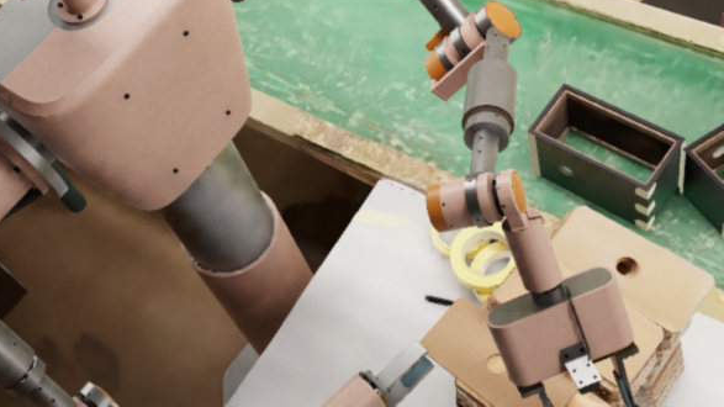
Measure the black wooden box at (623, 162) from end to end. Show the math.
Physical size ≈ 24.7 cm
Edges: (536, 119), (676, 189)
Size in pixels = √((676 − 536)² + (189 − 119)²) = 157 px
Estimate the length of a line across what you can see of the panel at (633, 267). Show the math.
Physical size ≈ 19.3 cm
Edges: (563, 223), (697, 308)
Size in pixels = √((697 − 563)² + (308 − 223)²) = 159 px
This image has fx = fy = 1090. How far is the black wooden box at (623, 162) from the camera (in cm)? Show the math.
Distance from the camera = focal length × physical size ÷ size in pixels = 1090 × 24.7 ÷ 157 = 171.5 cm
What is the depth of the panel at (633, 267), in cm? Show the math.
Distance from the camera = focal length × physical size ÷ size in pixels = 1090 × 19.3 ÷ 159 = 132.3 cm
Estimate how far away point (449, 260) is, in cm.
179.8
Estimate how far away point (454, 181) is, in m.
1.168
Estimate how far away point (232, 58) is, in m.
1.469
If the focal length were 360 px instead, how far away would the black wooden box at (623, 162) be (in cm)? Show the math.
Distance from the camera = focal length × physical size ÷ size in pixels = 360 × 24.7 ÷ 157 = 56.6 cm
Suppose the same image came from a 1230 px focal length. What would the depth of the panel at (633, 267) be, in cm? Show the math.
Distance from the camera = focal length × physical size ÷ size in pixels = 1230 × 19.3 ÷ 159 = 149.3 cm
